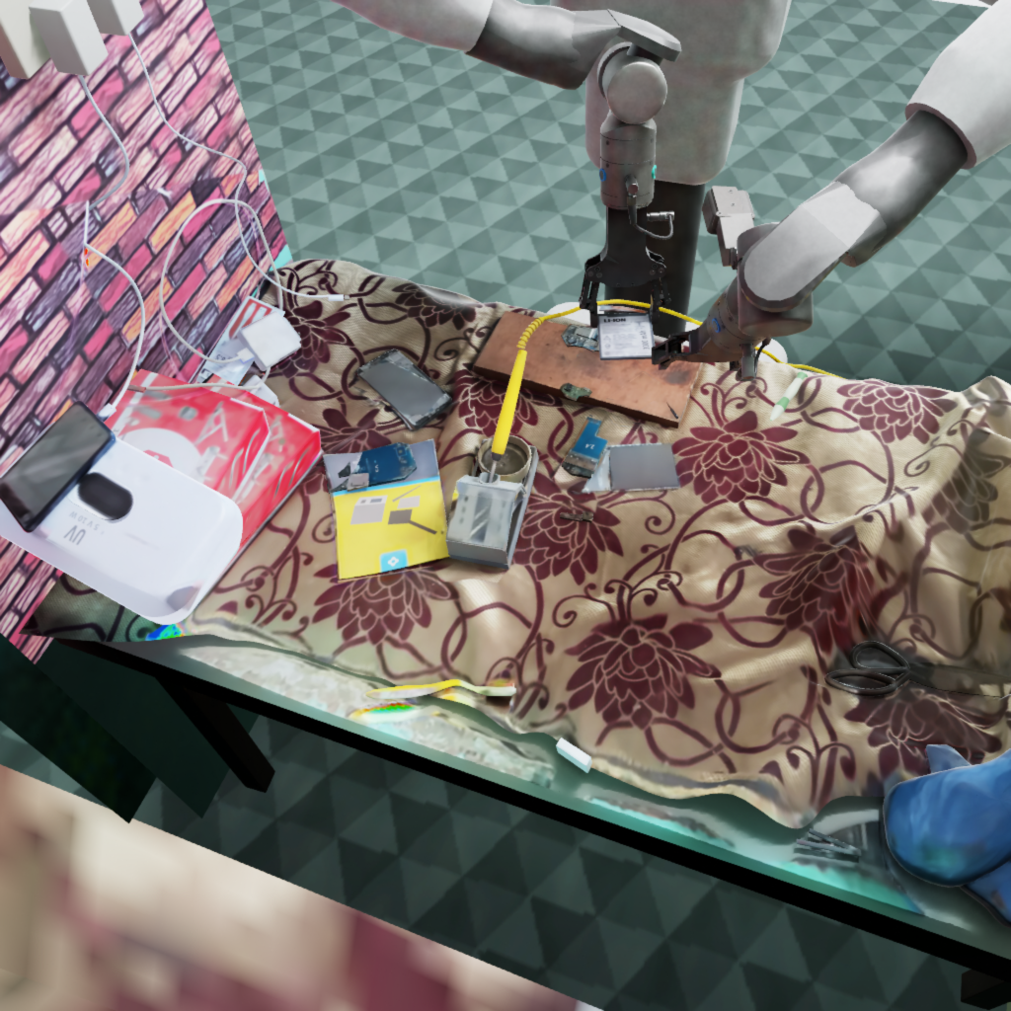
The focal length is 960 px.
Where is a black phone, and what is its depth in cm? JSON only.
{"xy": [41, 469], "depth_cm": 98.0}
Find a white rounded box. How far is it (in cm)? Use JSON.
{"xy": [162, 531], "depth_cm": 96.8}
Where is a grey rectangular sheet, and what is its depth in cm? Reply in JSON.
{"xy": [637, 463], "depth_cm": 119.7}
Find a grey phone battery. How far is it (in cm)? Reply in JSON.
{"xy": [619, 344], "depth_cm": 110.9}
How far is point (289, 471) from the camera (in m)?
1.174
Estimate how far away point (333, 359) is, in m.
1.316
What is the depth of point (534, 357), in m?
1.285
